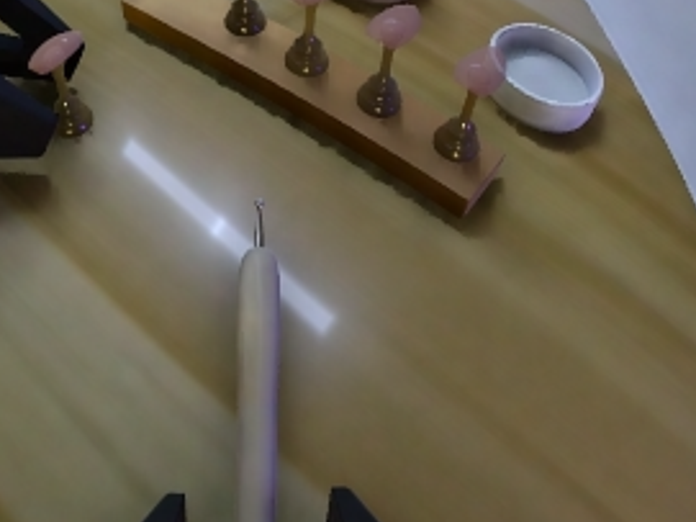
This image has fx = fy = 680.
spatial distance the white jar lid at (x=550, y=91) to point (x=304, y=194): 7.8 centimetres.
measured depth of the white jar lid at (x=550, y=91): 18.1 centimetres.
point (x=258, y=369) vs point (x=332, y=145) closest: Point (x=258, y=369).
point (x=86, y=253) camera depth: 14.0 centimetres.
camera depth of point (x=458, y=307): 14.5 centimetres.
